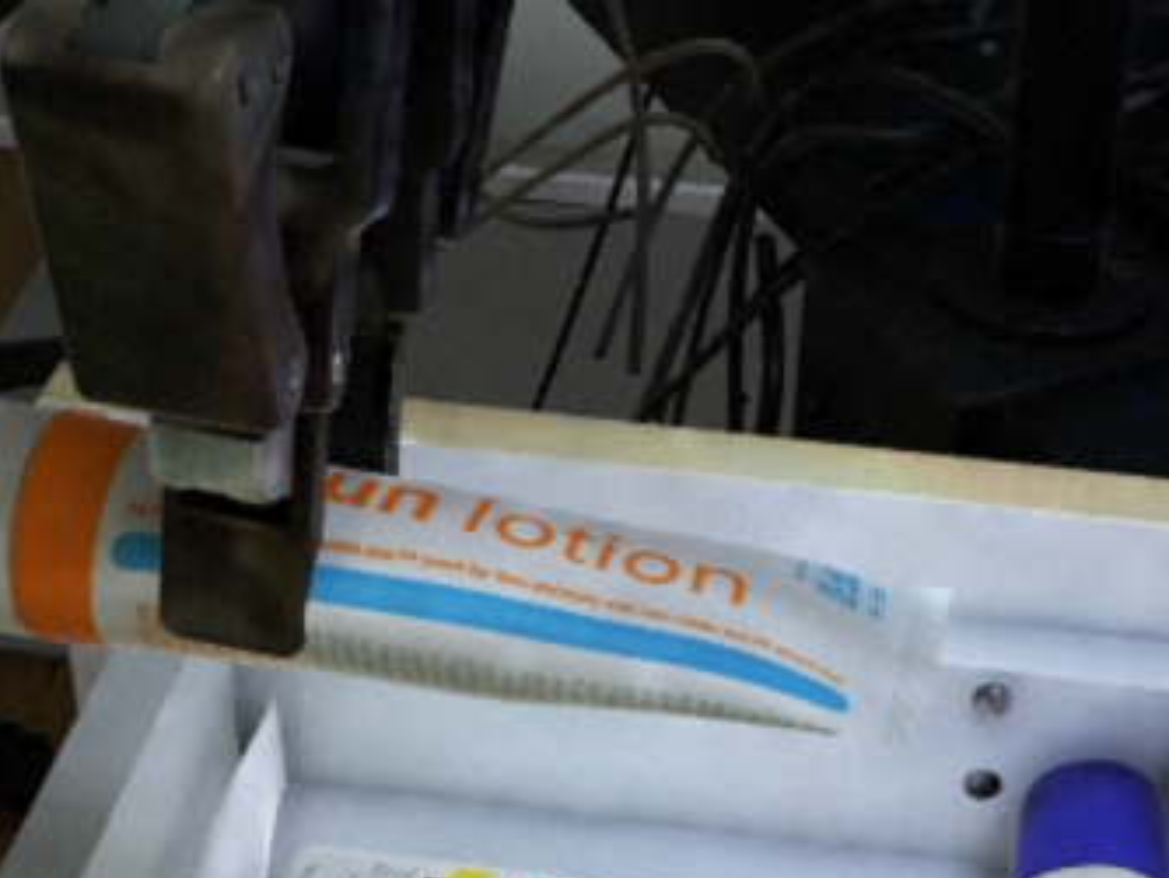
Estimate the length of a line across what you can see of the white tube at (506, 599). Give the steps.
Physical size ≈ 13.2 cm
Endpoints: (14, 518), (937, 671)
Size in pixels = √((937 − 14)² + (671 − 518)²) = 936 px
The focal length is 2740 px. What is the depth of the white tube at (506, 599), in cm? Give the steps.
Distance = focal length × physical size ÷ size in pixels = 2740 × 13.2 ÷ 936 = 38.6 cm
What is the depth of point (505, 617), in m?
0.377
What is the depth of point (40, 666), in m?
1.769
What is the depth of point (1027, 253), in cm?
76.7
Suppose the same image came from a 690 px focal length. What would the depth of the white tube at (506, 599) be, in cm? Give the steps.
Distance = focal length × physical size ÷ size in pixels = 690 × 13.2 ÷ 936 = 9.7 cm
